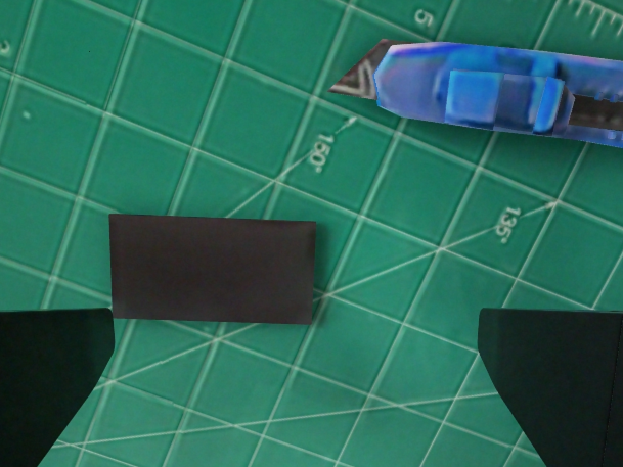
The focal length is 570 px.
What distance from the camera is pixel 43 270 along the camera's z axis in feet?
0.547

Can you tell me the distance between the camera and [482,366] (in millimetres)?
177

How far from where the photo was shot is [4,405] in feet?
0.308

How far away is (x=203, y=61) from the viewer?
0.507ft

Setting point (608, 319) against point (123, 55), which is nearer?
point (608, 319)

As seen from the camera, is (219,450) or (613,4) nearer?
(613,4)

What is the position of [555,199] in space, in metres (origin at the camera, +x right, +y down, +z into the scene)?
(0.070, -0.010, 0.166)

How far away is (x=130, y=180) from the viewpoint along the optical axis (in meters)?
0.161

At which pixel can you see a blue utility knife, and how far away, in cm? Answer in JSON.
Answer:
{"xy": [510, 83], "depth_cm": 14.5}

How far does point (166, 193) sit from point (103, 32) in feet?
0.150

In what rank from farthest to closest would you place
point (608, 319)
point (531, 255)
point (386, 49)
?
1. point (531, 255)
2. point (386, 49)
3. point (608, 319)

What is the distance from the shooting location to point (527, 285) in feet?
0.563

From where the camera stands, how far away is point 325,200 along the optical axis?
164 millimetres

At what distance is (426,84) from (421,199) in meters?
0.034

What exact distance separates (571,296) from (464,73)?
0.077 metres

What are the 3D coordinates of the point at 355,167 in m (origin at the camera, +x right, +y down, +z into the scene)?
(0.012, -0.019, 0.162)

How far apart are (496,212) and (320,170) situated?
52 millimetres

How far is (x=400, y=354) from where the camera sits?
0.176 metres
